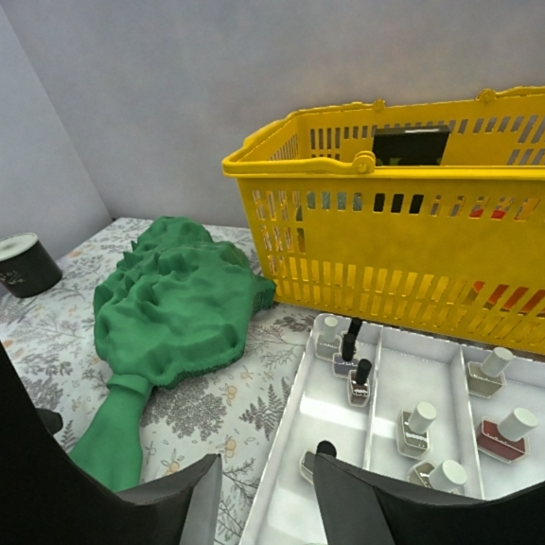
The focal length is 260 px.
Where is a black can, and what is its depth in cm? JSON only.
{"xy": [40, 273], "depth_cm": 52.9}
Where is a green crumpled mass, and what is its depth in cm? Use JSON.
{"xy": [191, 287], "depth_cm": 35.3}
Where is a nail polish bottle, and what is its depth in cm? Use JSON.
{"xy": [409, 438], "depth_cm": 23.3}
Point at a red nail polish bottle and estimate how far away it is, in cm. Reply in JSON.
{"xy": [491, 441], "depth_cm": 23.0}
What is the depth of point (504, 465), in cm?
23.6
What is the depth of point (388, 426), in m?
0.272
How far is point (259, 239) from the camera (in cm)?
34.9
